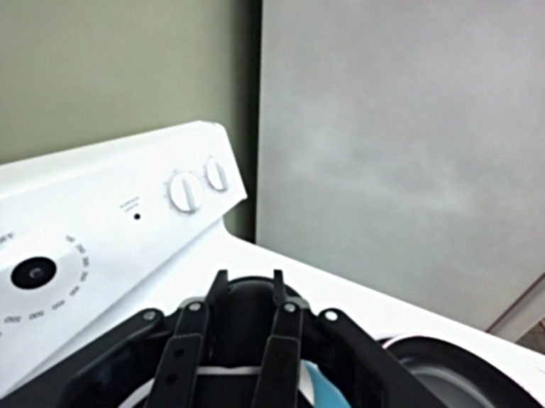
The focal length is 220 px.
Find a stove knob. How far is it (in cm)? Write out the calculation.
Position in the image: (185, 183)
Opposite edges: (185, 173), (185, 210)
Size in the image = 210 - 173 = 37 px
Physical size: about 4.9 cm
Distance from the camera = focal length * physical size / size in the image = 220 * 4.9 / 37 = 29.1 cm
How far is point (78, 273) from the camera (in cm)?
19.9
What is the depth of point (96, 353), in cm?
7.9
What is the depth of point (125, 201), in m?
0.24
